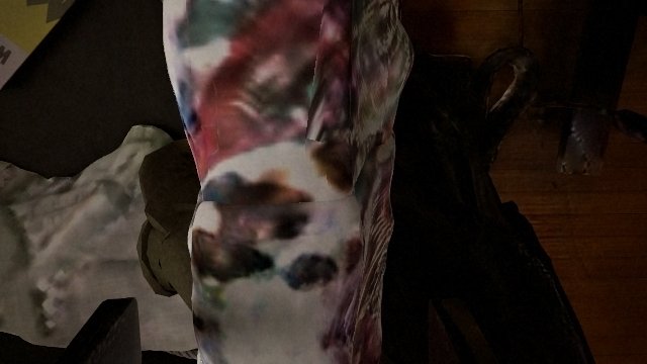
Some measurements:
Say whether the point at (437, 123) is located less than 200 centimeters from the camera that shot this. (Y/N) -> Y
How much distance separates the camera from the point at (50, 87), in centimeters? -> about 50.7 centimeters
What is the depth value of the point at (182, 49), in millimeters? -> about 92 millimeters
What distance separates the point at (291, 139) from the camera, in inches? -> about 3.8 inches
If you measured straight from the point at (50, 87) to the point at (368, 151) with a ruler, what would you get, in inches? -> about 19.5 inches
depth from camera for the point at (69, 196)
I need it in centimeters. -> about 50.8 centimeters
